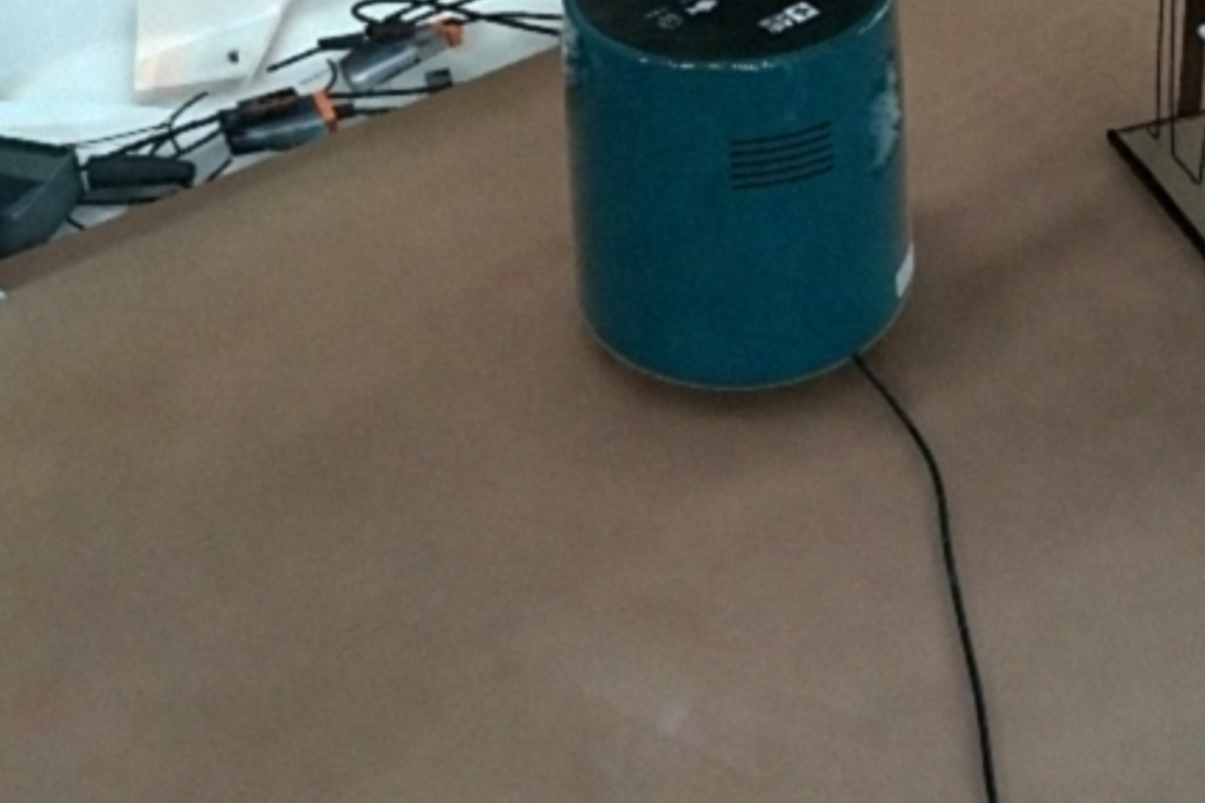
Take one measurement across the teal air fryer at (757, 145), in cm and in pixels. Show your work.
True size ≈ 22.1 cm
Edge pixels: (567, 156), (907, 137)
Size in the image = √((907 - 567)² + (156 - 137)²) = 341 px
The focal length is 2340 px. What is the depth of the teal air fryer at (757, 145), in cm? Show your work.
Depth = focal length · true size / size in the image = 2340 · 22.1 / 341 = 151.7 cm
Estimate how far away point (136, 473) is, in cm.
152.7
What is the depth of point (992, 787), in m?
1.264
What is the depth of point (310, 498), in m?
1.498
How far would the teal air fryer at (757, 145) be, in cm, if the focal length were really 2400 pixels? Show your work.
Depth = focal length · true size / size in the image = 2400 · 22.1 / 341 = 155.5 cm
